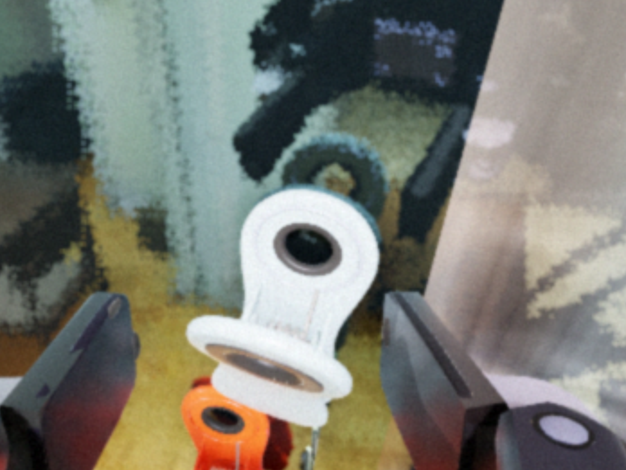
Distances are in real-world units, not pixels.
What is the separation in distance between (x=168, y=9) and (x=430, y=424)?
8.9 centimetres

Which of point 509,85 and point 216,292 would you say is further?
point 216,292

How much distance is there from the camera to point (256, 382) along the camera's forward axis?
0.361 ft

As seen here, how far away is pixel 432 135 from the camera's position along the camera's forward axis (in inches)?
3.72

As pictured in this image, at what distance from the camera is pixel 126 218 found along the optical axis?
0.127 m

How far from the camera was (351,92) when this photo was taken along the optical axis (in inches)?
3.65

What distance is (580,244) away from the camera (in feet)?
0.334

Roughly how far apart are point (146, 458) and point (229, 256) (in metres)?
0.147

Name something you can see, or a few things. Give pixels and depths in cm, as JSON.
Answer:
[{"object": "clamp", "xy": [267, 375], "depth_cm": 9.6}]

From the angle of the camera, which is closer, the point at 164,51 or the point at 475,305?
the point at 164,51

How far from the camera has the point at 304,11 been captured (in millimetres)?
86

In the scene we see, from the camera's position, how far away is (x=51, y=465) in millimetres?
58

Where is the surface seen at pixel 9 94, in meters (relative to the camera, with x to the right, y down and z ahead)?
(-0.079, -0.036, 0.112)

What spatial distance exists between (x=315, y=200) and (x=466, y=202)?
0.032 m

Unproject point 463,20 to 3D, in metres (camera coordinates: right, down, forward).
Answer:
(0.025, -0.037, 0.082)

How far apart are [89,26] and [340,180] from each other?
65mm

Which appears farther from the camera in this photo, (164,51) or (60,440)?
(164,51)

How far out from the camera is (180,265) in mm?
133
